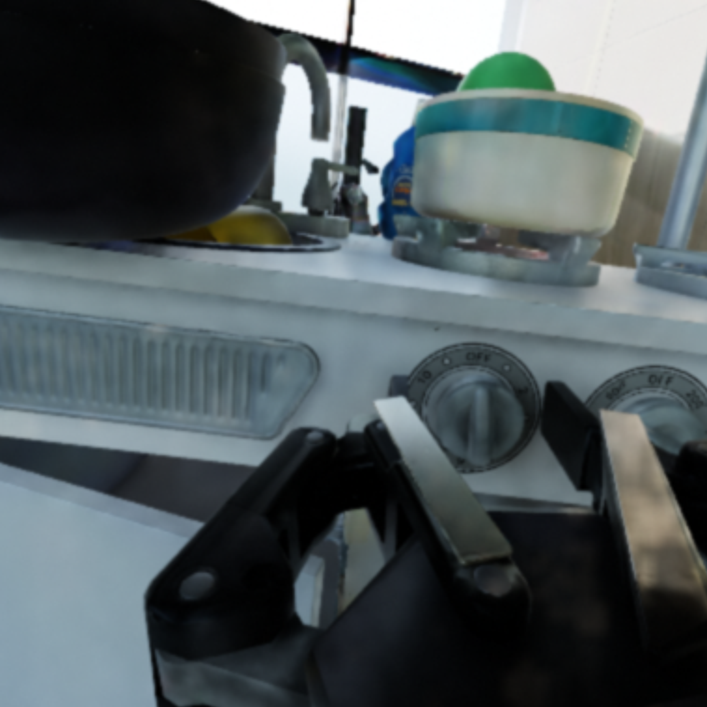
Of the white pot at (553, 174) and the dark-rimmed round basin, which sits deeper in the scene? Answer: dark-rimmed round basin
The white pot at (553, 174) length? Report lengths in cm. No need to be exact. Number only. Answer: 11
